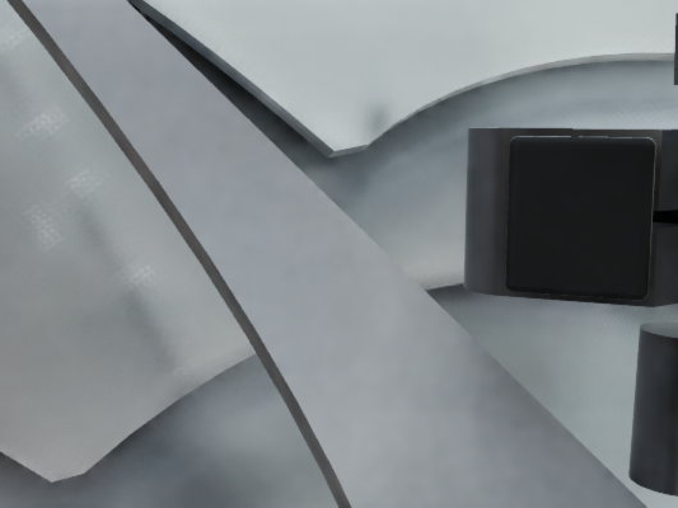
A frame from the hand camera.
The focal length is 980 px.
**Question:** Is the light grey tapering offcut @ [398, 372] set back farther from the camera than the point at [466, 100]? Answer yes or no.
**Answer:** No.

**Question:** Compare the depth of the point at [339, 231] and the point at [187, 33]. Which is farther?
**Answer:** point at [187, 33]

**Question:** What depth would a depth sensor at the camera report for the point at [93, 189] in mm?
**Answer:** 184

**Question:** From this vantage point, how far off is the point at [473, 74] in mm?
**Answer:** 203

